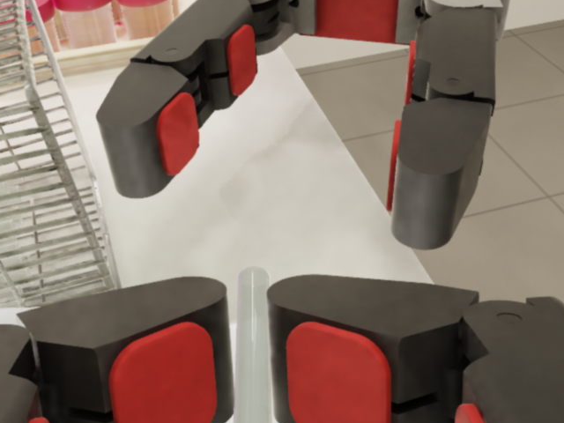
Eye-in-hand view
### how far away is the spot at x=368, y=152 from the camera in this shot
78.0 in

### depth from camera for the spot at x=320, y=370
6.4 in

### Camera-to-spot at x=529, y=413 range?
4.6 in

### How far back from the lens is the spot at x=458, y=268?
63.0 in

### Guess how far the spot at x=128, y=398 is from the lens.
6.1 in

